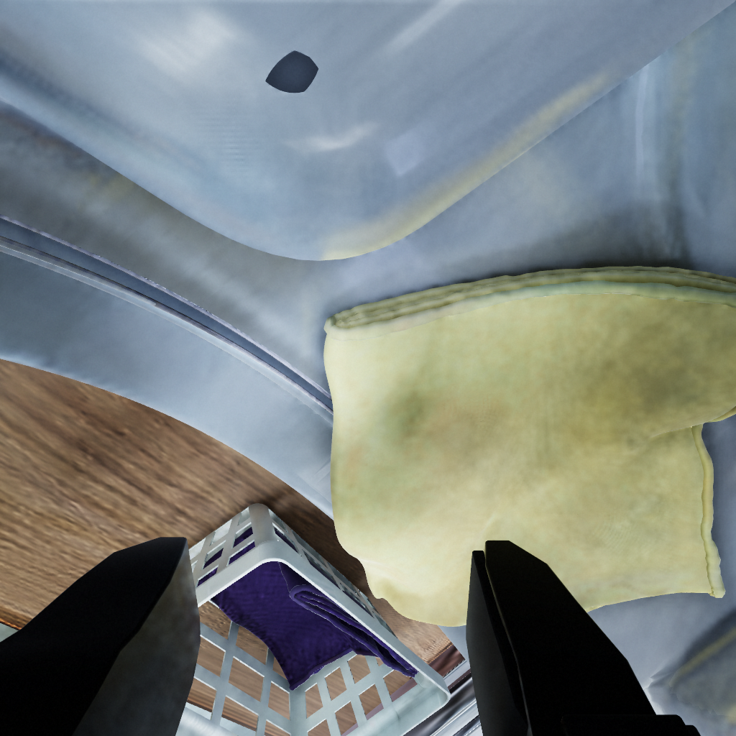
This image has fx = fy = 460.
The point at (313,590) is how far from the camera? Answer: 0.193 m
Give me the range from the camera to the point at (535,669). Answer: 0.058 m
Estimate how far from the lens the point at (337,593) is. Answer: 0.193 m
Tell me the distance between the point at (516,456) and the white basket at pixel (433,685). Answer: 0.192 m
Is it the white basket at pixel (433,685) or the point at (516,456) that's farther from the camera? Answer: the white basket at pixel (433,685)
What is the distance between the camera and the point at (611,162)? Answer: 0.094 m
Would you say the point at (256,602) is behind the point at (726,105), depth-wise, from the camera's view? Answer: yes
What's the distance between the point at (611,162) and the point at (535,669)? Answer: 0.092 m
